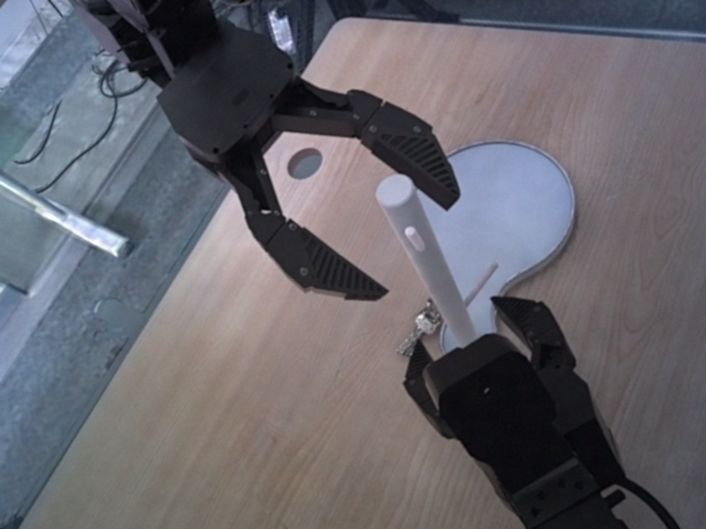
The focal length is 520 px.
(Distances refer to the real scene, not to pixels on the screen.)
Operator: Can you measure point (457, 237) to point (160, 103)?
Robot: 0.327 m
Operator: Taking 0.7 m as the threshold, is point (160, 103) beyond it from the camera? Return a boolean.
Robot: false
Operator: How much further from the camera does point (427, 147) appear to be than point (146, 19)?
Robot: 0.049 m
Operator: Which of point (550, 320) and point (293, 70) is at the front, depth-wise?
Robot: point (293, 70)
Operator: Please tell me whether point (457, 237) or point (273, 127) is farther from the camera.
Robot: point (457, 237)
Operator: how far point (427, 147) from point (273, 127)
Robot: 0.101 m
